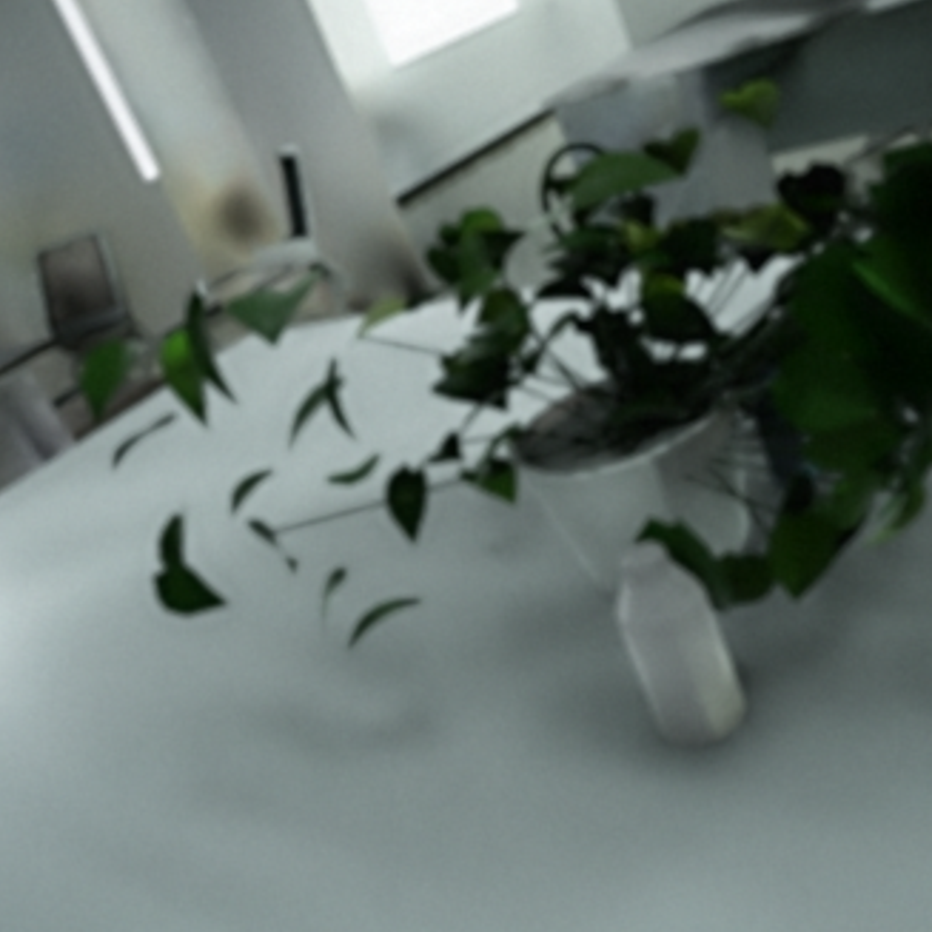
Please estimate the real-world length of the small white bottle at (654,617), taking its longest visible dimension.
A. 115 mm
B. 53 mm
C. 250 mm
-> A
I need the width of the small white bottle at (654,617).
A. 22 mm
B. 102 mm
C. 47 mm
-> C
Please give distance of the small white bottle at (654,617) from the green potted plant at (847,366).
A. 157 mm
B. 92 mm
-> A
